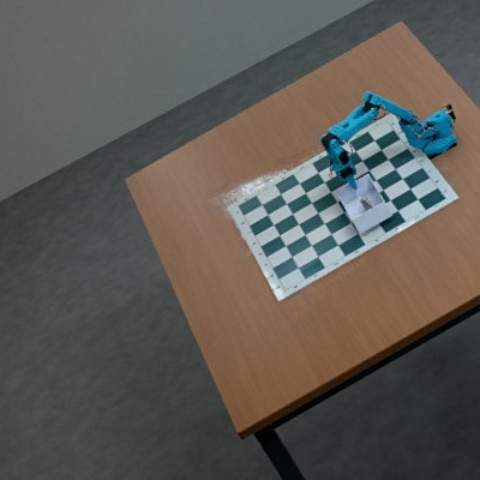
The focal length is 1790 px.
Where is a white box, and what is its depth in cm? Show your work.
Pixel: (370, 216)
Endpoints: (348, 213), (380, 194)
Size in the image = √((380 − 348)² + (213 − 194)²) = 37 px
Physical size ≈ 9.4 cm
Distance from the camera = focal length × physical size / size in the image = 1790 × 9.4 / 37 = 454.8 cm
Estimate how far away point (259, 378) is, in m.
4.194
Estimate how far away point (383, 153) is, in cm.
468.3
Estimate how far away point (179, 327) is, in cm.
581.6
